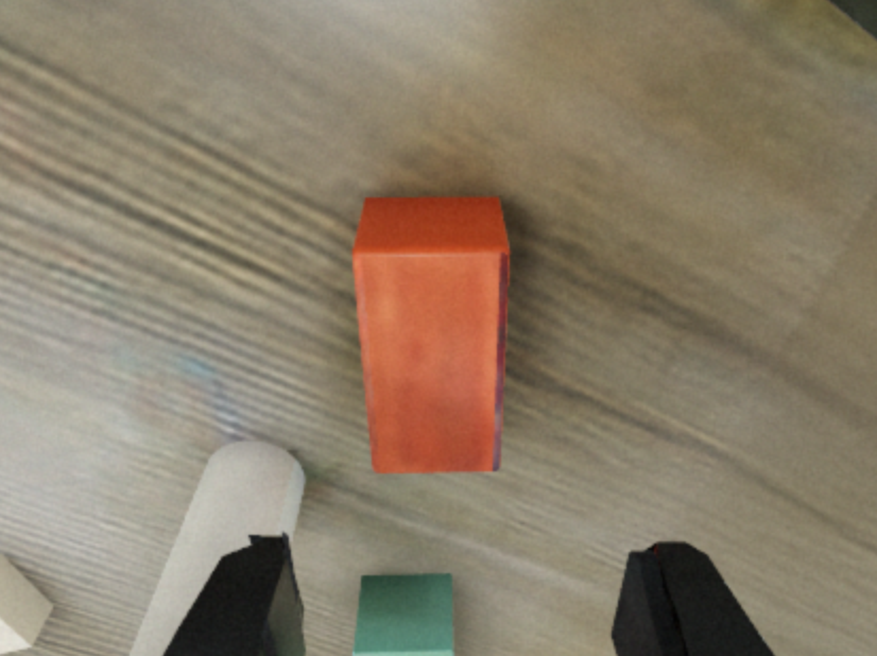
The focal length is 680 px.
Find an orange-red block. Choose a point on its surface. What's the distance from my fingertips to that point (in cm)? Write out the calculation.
Where the fingertips would meet: pixel (461, 573), depth ≈ 10.9 cm
Orange-red block: pixel (430, 381), depth ≈ 14.7 cm
Forward = object depth − fingertip depth = 14.7 − 10.9 = 3.8 cm
Right of the fingertips ≈ -0.6 cm
Down from the fingertips ≈ -2.8 cm
Straight-line distance = √(forward² + right² + down²) = √(3.8² + (-0.6)² + (-2.8)²) = 4.8 cm
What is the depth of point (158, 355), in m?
0.177
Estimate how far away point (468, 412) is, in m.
0.151
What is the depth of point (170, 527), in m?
0.212
